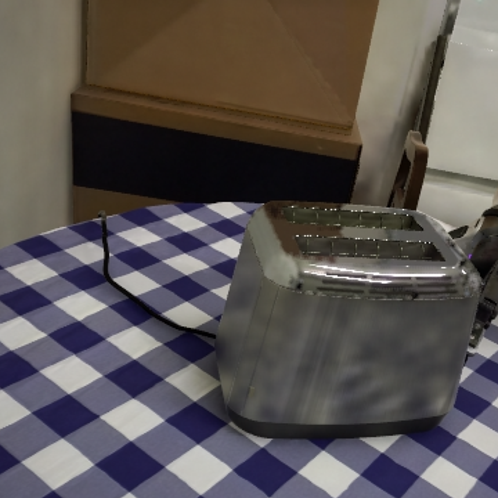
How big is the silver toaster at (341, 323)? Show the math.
True size ≈ 24.0 cm
Endpoints: (223, 314), (470, 333)
Size in the image = √((470 - 223)² + (333 - 314)²) = 248 px
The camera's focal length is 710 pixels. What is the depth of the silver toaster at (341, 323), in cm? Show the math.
Distance = focal length · true size / size in the image = 710 · 24.0 / 248 = 68.7 cm
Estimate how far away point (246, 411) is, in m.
0.660
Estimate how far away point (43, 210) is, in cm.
130.4
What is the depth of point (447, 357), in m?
0.681
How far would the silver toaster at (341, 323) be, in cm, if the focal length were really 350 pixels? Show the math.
Distance = focal length · true size / size in the image = 350 · 24.0 / 248 = 33.9 cm
